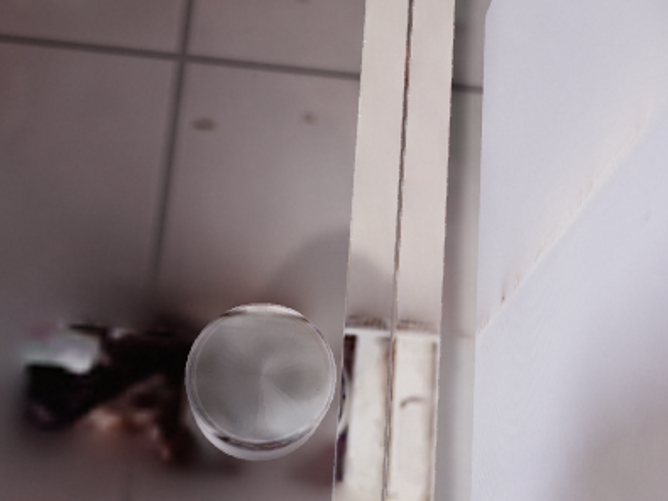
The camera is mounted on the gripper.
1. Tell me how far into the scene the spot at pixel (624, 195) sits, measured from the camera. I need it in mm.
580 mm.
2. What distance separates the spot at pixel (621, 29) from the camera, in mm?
611 mm.
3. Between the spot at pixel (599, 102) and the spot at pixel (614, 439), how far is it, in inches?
7.3 in.
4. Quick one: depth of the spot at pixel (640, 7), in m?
0.582 m.
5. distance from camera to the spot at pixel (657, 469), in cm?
50.0 cm.
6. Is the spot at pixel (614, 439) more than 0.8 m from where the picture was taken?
No.
